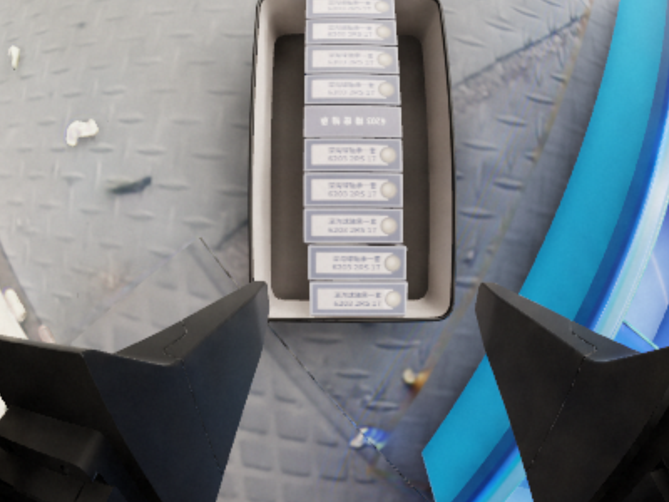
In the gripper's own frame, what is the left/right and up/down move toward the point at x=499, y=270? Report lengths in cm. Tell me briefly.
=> It's 8.7 cm right and 3.6 cm down.
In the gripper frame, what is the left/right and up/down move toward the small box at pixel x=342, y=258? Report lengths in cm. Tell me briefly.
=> Move the gripper 1.1 cm left and 1.2 cm down.
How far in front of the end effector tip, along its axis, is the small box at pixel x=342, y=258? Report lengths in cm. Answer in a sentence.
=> Along the tool axis, the small box at pixel x=342, y=258 sits beyond the tool tip by 5.6 cm.
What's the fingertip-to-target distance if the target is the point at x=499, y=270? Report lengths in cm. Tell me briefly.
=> Distance from the fingertips to the point at x=499, y=270: 13.9 cm.
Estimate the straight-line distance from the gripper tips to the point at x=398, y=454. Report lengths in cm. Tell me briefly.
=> The point at x=398, y=454 sits 16.9 cm from the gripper's fingertips.
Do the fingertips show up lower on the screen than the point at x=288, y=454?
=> No.
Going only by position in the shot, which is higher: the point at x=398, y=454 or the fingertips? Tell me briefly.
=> In the shot, the fingertips appear higher than the point at x=398, y=454.
